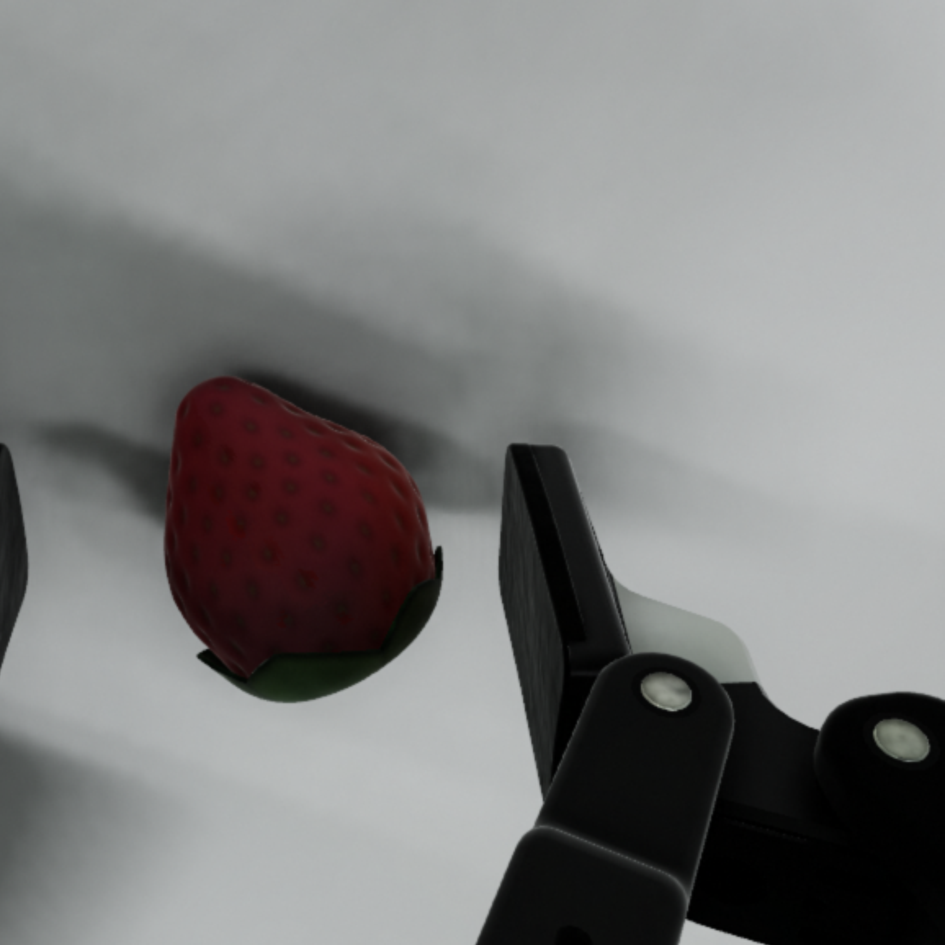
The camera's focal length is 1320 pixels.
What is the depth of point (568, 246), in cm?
14.5
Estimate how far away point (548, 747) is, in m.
0.131
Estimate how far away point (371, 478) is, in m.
0.148
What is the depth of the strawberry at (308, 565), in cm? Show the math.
Physical size ≈ 3.3 cm
Endpoints: (166, 498), (427, 622)
Apparent size = √((427 - 166)² + (622 - 498)²) = 289 px
Depth = focal length × physical size / apparent size = 1320 × 3.3 / 289 = 15.1 cm
